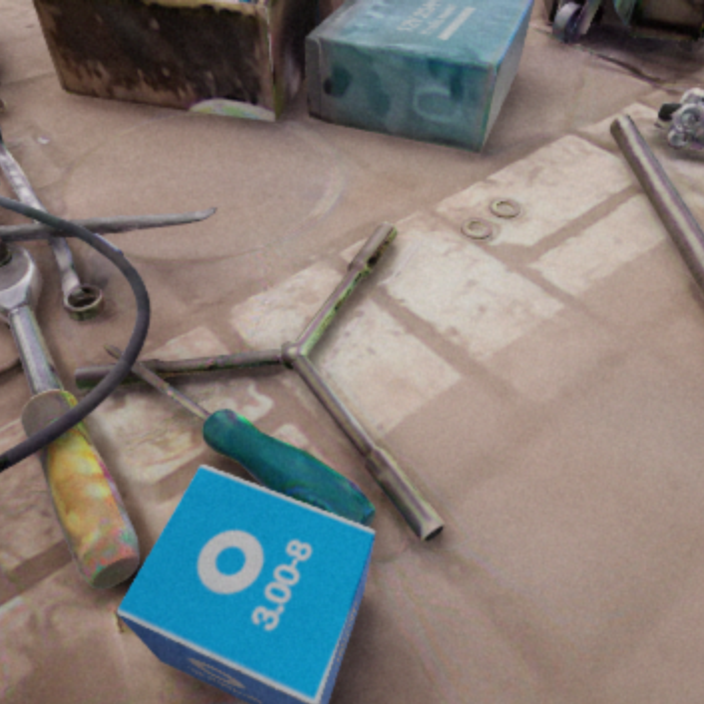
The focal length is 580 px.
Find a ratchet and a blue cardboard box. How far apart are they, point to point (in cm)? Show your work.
Ratchet: pixel (96, 555), depth: about 25.0 cm
Blue cardboard box: pixel (260, 593), depth: about 20.0 cm
Difference across the image: about 8.0 cm
Depth difference = 25.0 - 20.0 = 5.0 cm
Straight-line distance = sqrt(difference across the image^2 + depth difference^2) = sqrt(8.0^2 + 5.0^2) = 9.4 cm
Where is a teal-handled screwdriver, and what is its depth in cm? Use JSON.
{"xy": [238, 437], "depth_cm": 29.4}
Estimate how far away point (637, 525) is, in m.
0.296
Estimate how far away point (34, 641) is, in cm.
25.4
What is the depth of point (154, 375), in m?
0.324
